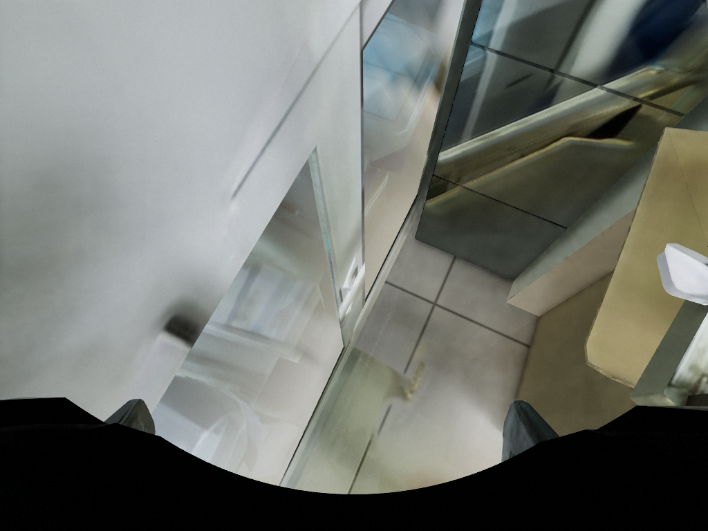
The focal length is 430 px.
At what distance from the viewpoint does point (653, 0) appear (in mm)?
412

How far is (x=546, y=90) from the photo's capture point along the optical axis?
0.551 metres

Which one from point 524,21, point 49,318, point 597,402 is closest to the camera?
point 49,318

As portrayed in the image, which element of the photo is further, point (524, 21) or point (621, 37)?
point (524, 21)

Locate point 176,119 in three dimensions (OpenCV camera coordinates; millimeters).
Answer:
(-57, -47, 140)

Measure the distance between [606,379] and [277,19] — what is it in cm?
64.1

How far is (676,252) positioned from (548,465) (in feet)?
0.937

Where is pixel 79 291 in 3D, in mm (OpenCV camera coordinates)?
(-83, 8, 132)

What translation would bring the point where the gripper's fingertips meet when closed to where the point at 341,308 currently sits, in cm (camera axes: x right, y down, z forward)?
(-0.9, 1.9, 50.0)

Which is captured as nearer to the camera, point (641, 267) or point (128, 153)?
point (128, 153)

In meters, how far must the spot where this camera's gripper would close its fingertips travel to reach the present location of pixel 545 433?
0.055

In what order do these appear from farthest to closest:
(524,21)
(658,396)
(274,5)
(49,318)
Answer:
(524,21), (658,396), (274,5), (49,318)

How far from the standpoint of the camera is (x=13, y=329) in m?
0.115

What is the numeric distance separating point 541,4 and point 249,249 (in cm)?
43.5

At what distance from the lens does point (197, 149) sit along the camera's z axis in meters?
0.156

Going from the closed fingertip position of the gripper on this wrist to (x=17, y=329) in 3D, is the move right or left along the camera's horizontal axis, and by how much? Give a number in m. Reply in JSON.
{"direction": "left", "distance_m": 0.083}

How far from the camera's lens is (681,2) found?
403 mm

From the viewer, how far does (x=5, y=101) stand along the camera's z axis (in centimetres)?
9.0

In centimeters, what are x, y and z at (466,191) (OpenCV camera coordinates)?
(21.3, -14.0, 82.2)

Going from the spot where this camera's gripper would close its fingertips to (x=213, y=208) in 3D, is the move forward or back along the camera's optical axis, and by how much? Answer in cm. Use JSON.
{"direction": "forward", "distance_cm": 6.7}

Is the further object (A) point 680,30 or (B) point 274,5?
(A) point 680,30

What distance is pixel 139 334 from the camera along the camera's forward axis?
17.1 centimetres

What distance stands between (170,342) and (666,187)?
470 mm

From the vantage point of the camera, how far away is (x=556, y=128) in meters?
0.595

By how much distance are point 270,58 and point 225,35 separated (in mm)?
34

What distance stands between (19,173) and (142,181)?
0.040m

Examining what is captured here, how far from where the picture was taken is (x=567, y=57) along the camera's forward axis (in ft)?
1.641
